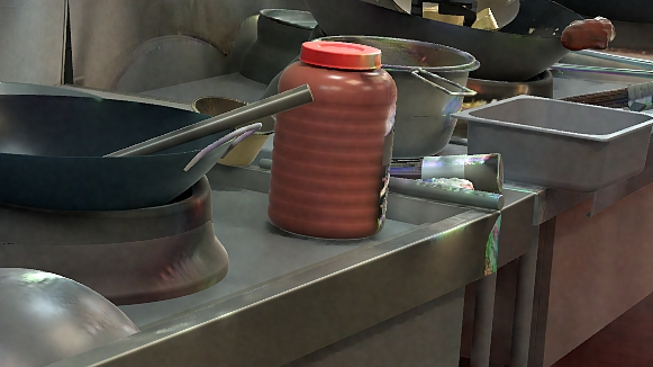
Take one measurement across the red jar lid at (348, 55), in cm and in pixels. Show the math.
Real span ≈ 11.7 cm
Edges: (301, 50), (380, 59)
Apparent span = √((380 − 301)² + (59 − 50)²) = 80 px
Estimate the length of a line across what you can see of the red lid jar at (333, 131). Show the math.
Real span ≈ 24.9 cm
Edges: (324, 238), (339, 68)
Apparent span = √((339 − 324)² + (238 − 68)²) = 171 px
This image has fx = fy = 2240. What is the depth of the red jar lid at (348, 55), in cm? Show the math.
Distance = focal length × real span ÷ apparent span = 2240 × 11.7 ÷ 80 = 327.6 cm
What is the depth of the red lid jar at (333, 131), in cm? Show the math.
Distance = focal length × real span ÷ apparent span = 2240 × 24.9 ÷ 171 = 326.2 cm
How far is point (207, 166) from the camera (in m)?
2.893
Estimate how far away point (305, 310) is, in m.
2.829
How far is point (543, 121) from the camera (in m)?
3.869
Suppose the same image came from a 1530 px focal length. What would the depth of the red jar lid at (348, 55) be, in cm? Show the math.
Distance = focal length × real span ÷ apparent span = 1530 × 11.7 ÷ 80 = 223.8 cm
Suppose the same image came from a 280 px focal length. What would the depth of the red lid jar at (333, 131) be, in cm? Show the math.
Distance = focal length × real span ÷ apparent span = 280 × 24.9 ÷ 171 = 40.8 cm
